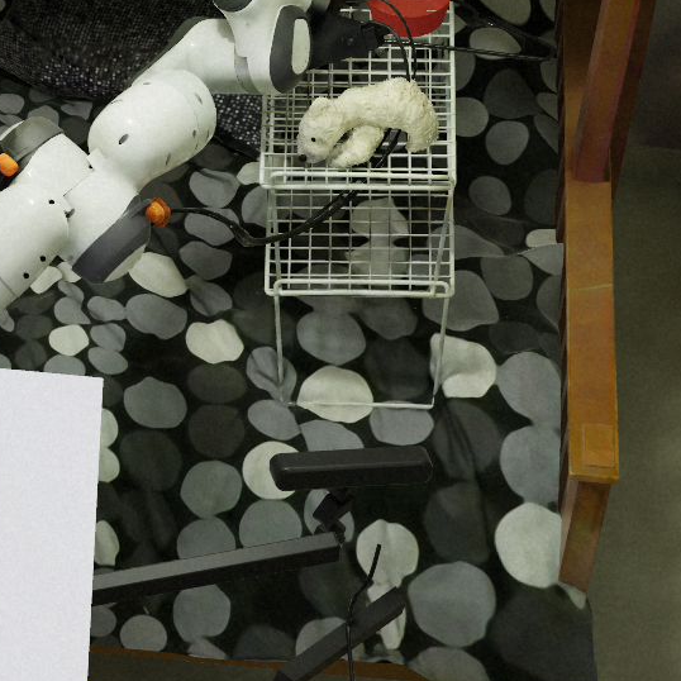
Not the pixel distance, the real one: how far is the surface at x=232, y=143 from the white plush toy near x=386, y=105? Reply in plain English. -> Just about 2ft.
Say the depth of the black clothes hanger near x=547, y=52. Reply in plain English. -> The depth is 13ft.
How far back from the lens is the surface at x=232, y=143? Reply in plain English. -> 14ft.
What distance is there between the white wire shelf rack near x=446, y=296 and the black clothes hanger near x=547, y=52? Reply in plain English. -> About 1ft.
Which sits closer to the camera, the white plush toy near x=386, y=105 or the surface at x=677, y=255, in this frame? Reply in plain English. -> The closer one is the white plush toy near x=386, y=105.
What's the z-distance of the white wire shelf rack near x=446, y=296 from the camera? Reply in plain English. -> 13ft.
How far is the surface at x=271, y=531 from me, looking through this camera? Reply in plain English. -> Somewhere near 13ft.
